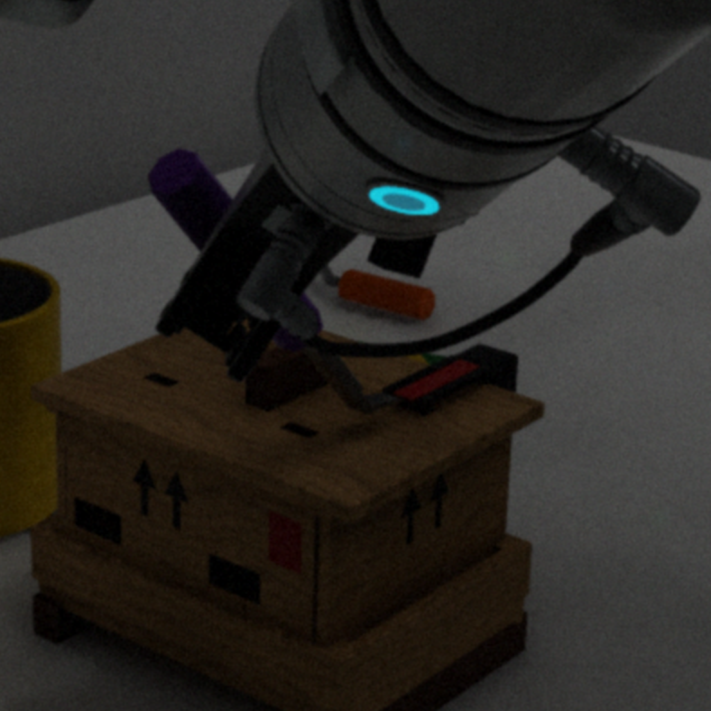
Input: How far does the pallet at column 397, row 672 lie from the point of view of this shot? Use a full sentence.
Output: The camera is separated from the pallet at column 397, row 672 by 629mm.
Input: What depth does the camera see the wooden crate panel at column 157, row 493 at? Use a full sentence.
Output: The distance from the camera to the wooden crate panel at column 157, row 493 comes out to 637mm.
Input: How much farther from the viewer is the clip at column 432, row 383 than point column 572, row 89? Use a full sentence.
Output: The additional distance from the camera to the clip at column 432, row 383, beyond point column 572, row 89, is 323mm.
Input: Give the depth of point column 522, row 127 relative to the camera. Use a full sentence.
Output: Along the camera's viewing axis, point column 522, row 127 is 346mm out.
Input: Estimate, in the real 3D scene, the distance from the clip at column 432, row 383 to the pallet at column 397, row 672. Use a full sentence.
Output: The straight-line distance between the clip at column 432, row 383 and the pallet at column 397, row 672 is 88mm.
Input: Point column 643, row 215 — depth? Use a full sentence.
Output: In this image, the depth of point column 643, row 215 is roughly 404mm.
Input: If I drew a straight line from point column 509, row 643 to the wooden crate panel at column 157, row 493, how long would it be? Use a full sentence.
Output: The distance from point column 509, row 643 to the wooden crate panel at column 157, row 493 is 126mm.
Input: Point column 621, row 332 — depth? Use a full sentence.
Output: In this image, the depth of point column 621, row 332 is roughly 947mm.
